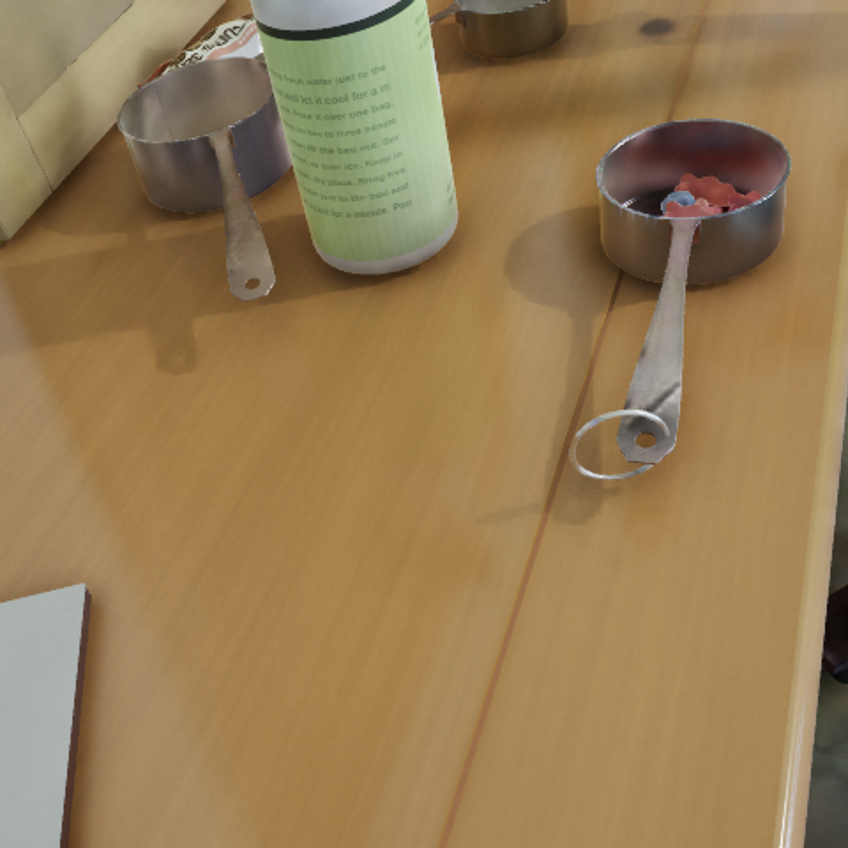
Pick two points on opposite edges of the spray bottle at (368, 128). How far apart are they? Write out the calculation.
Physical size ≈ 6.4 cm
Edges: (286, 141), (443, 117)
Apparent size = √((443 − 286)² + (141 − 117)²) = 159 px
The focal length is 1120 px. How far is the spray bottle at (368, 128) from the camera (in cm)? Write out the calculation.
Depth = focal length × physical size ÷ apparent size = 1120 × 6.4 ÷ 159 = 45.1 cm
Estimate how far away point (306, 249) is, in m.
0.52
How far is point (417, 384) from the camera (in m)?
0.43
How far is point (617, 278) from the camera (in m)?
0.45
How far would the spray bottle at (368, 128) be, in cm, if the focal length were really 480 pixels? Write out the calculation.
Depth = focal length × physical size ÷ apparent size = 480 × 6.4 ÷ 159 = 19.3 cm
